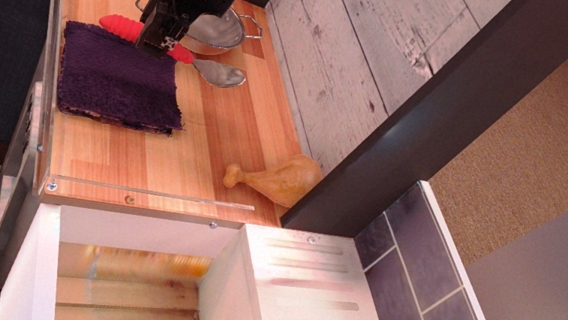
Question: How far away from the viewer does the spot at pixel column 29, row 134 sit? Give it in m. Number only.
Answer: 0.568

Question: How long would a straight line from the purple cloth at column 135, row 80 to the toy chicken drumstick at column 277, row 186 be? Give it in m. Number only.
Answer: 0.159

Question: Need depth of the toy chicken drumstick at column 277, row 186 from the camera. Give it in m. Number only.
Answer: 0.506

Question: What distance separates the spoon at column 217, row 77 from the camera? Give it in m. Number only.
Answer: 0.523

Question: Going by depth from the camera, is the purple cloth at column 135, row 80 the nearer one relative to the spot at pixel column 458, row 221? Yes or no?
Answer: yes

Question: Measured from the camera, is the spot at pixel column 25, row 221 farther than the spot at pixel column 523, row 176? Yes or no?
Answer: no

Question: Where along the depth axis is the spot at pixel column 78, row 288, counting from the camera? Give it in m. Number only.
Answer: 0.490

